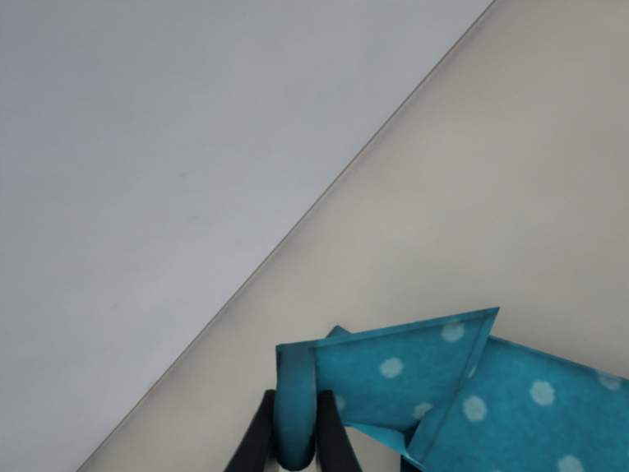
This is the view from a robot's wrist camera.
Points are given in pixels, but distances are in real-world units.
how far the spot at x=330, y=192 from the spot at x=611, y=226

~18.0cm

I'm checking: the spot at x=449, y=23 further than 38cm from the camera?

Nope.

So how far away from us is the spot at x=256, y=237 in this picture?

About 23.5cm.

